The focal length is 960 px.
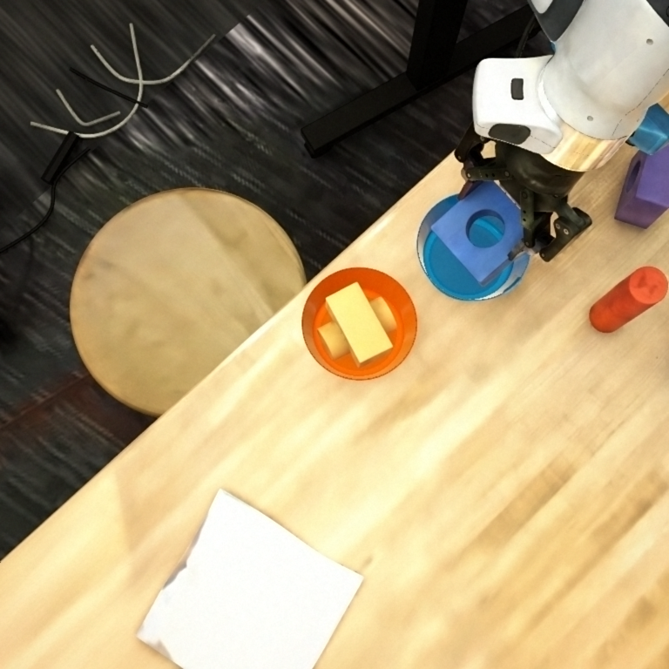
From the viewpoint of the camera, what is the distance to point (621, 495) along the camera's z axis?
3.294 feet

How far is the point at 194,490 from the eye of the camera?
1002mm

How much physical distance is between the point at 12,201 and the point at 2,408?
455 millimetres

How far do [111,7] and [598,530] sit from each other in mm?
1722

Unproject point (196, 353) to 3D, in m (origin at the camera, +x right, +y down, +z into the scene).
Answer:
(-0.193, 0.026, 1.345)

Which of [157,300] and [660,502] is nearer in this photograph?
[660,502]

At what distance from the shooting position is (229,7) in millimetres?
2199

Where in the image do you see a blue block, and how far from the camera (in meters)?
(484, 260), 0.947 meters

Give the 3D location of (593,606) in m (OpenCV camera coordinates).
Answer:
(0.265, 0.278, 0.981)

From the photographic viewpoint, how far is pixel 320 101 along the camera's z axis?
2152mm

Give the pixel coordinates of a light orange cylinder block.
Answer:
(331,341)

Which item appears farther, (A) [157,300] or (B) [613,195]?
(A) [157,300]

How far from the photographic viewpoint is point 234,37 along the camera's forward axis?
7.161ft

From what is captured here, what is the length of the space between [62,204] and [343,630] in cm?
140.8

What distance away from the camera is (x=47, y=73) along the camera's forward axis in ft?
7.107

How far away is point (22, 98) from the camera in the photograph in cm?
215.4

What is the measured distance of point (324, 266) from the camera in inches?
81.79

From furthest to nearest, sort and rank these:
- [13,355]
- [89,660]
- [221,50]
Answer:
[221,50], [13,355], [89,660]

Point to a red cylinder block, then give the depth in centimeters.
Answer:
[628,293], 89.7 centimeters

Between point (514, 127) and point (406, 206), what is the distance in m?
0.314

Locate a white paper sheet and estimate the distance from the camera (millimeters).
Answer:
(274,580), 980 millimeters
